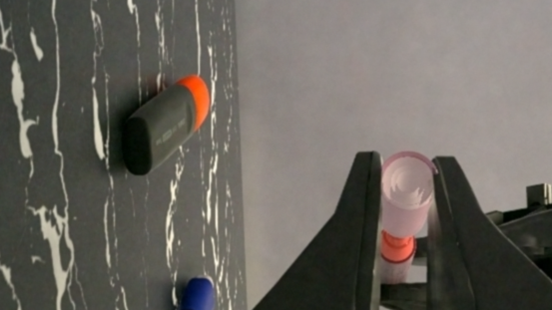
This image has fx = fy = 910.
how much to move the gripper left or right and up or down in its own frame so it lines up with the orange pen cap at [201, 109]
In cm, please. Left 8.9 cm; down 8.0 cm
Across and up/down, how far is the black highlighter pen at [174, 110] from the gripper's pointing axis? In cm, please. Left 9.2 cm; down 6.1 cm
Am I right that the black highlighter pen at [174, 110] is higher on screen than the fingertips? Yes
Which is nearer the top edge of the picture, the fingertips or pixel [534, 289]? The fingertips
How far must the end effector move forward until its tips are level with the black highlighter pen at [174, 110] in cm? 18.6 cm
